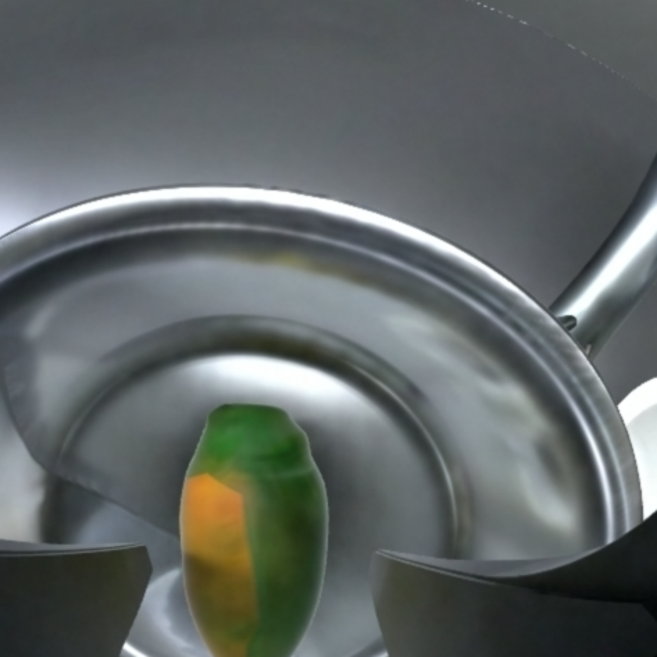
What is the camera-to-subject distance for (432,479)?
13.6 cm

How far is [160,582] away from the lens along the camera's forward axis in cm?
11.9

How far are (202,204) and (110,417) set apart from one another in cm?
10.3

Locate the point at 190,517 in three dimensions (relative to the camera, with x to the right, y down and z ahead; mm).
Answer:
(-34, 50, 91)

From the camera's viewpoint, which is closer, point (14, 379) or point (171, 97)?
point (14, 379)

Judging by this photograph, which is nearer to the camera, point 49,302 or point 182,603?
point 49,302

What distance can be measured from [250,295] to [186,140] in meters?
0.094

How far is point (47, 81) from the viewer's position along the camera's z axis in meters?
0.141

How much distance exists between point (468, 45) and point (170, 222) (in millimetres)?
209

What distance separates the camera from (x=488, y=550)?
0.113m

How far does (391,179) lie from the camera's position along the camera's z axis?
0.153 m

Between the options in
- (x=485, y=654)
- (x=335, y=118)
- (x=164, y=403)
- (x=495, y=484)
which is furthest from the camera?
(x=335, y=118)

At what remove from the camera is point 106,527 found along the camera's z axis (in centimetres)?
11.9

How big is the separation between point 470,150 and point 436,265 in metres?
0.129

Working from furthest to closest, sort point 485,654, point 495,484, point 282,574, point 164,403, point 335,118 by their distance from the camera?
point 335,118 → point 164,403 → point 495,484 → point 282,574 → point 485,654

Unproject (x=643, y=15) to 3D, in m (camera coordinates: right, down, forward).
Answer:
(0.340, -0.298, 0.224)

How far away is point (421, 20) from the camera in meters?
0.172

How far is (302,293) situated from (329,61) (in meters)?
0.139

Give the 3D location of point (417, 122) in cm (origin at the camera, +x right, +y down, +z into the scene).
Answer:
(4.2, -9.1, 15.9)

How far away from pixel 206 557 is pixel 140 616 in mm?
74

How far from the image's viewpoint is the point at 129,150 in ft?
0.465

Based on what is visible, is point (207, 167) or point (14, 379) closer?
point (14, 379)

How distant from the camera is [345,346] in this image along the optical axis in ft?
0.436
